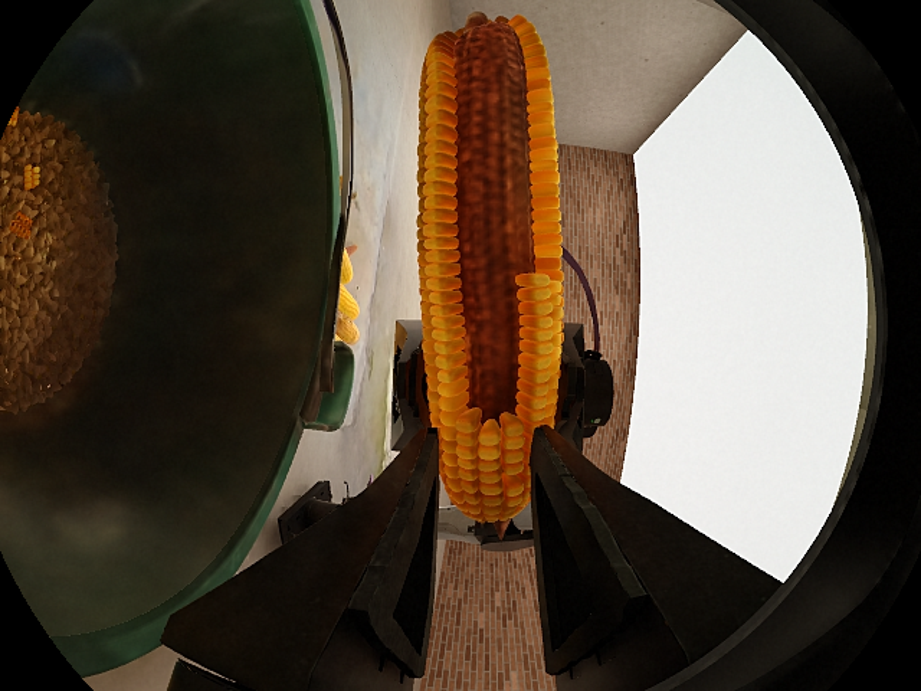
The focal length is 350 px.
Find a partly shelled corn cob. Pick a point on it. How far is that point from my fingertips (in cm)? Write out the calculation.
Where the fingertips would meet: at (484, 444), depth: about 9.7 cm
Partly shelled corn cob: at (468, 290), depth: about 10.3 cm
Ahead = object depth - fingertip depth = 10.3 - 9.7 = 0.6 cm
Right of the fingertips: about -0.5 cm
Down from the fingertips: about -4.5 cm
Distance = sqrt(ahead^2 + right^2 + down^2) = sqrt(0.6^2 + (-0.5)^2 + (-4.5)^2) = 4.6 cm
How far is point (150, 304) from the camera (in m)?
0.205
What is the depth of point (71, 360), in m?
0.154
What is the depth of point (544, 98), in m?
0.095
